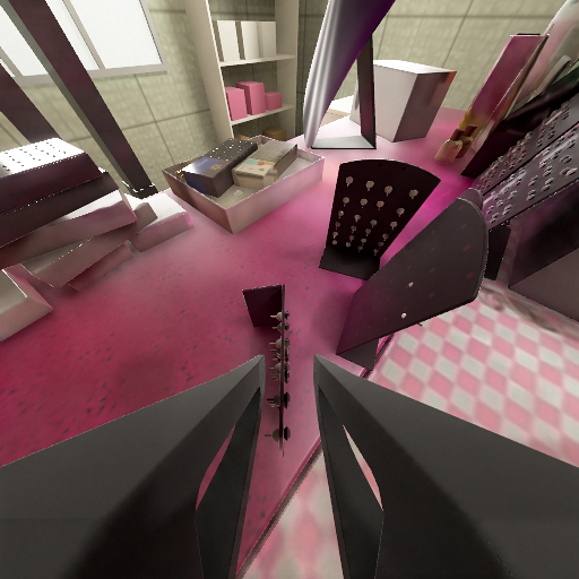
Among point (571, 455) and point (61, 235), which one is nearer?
point (571, 455)

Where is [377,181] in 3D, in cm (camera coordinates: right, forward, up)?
(5.8, 12.2, 7.2)

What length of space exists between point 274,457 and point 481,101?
24.00 inches

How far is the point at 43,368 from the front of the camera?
135 millimetres

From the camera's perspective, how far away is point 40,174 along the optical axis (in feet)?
0.406

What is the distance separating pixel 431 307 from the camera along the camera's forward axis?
0.230 feet

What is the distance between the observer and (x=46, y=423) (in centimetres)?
11.7

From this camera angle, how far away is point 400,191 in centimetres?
12.3

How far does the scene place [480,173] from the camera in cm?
29.8

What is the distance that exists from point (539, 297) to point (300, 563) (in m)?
0.265

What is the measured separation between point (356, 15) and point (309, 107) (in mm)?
137

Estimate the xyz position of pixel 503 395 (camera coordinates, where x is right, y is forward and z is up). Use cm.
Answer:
(15.0, 12.9, -7.4)

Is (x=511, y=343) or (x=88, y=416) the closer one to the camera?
(x=88, y=416)

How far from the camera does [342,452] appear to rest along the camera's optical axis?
0.197 feet

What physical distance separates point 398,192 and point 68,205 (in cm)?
24.5

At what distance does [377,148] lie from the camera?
1.234ft

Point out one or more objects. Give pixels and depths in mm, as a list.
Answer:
- black earring display stand (273, 304): 129 mm
- dark case (27, 224): 128 mm
- white case (68, 262): 149 mm

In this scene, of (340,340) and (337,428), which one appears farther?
(340,340)
